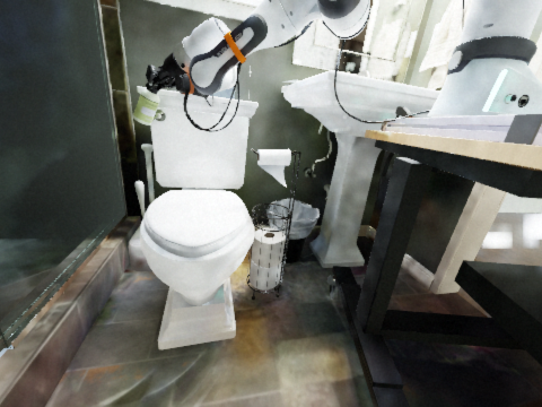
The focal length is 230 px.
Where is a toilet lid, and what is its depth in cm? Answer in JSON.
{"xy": [198, 215], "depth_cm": 71.2}
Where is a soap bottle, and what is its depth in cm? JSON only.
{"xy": [141, 113], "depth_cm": 81.6}
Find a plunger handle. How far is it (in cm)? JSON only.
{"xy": [145, 148], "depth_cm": 102.1}
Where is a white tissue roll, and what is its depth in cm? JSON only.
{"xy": [272, 158], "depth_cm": 78.9}
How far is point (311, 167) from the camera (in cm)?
138.6
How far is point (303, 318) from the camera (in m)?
0.908
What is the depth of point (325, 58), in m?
1.152
